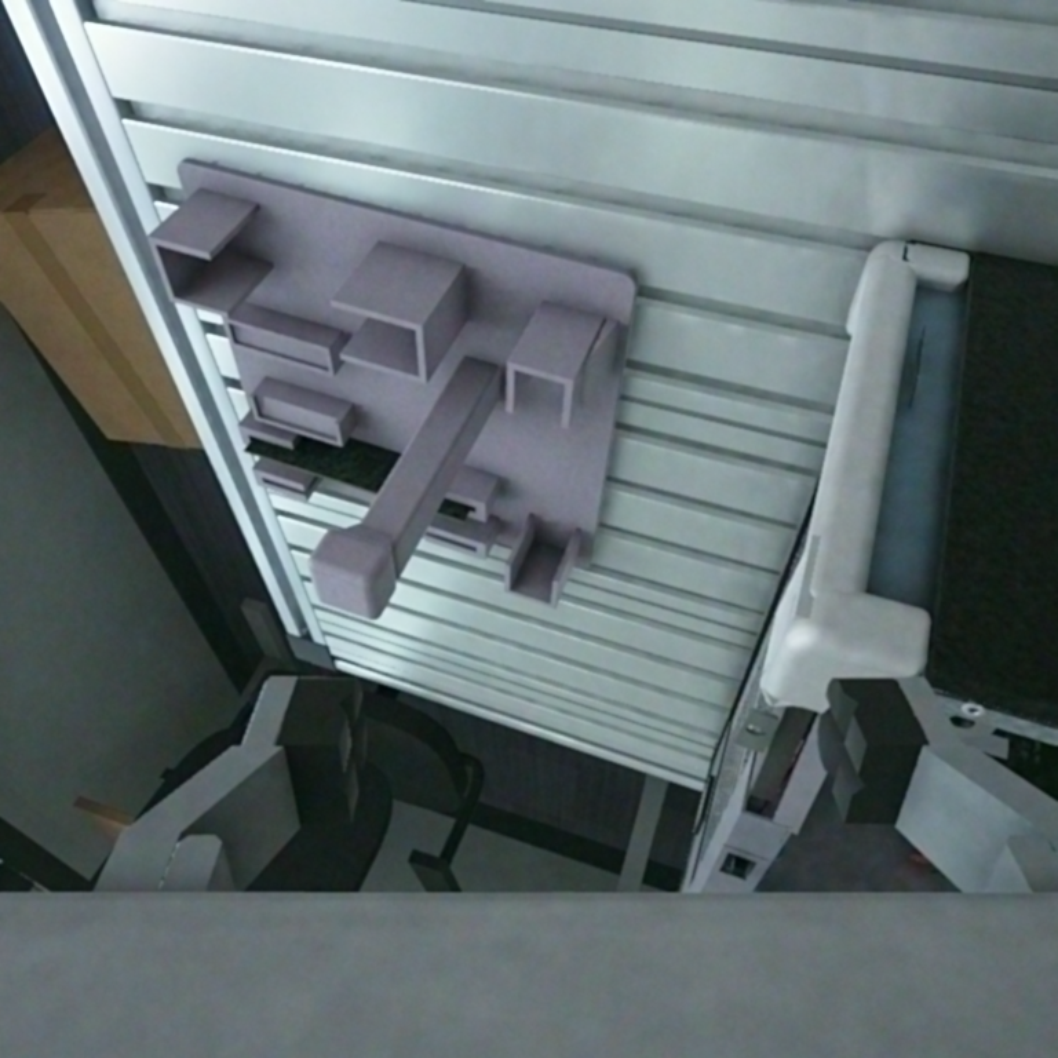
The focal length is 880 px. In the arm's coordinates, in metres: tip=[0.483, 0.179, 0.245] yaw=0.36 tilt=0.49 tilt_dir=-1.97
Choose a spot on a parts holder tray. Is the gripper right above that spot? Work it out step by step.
Parts holder tray: at (470, 396)
Going straight down, the gripper lands at: (809, 94)
Gap right in the picture ≈ -0.112 m
Gap up in the picture ≈ -0.143 m
Picture right, in the arm's axes = (cos(yaw), sin(yaw)) = (cos(0.36), sin(0.36)) = (0.936, 0.352)
Picture up, in the arm's axes = (-sin(yaw), cos(yaw)) = (-0.352, 0.936)
Move = gap right · picture right + gap up · picture up = -0.112 · (0.936, 0.352) + (-0.143) · (-0.352, 0.936) = (-0.054, -0.173) m
New position = tip + move = (0.483, 0.179) + (-0.054, -0.173) = (0.429, 0.006) m
Distance to move = √((-0.054)² + (-0.173)²) = 0.181 m
Lined up (within 0.02 m)? 0.181 ≥ 0.02, so no
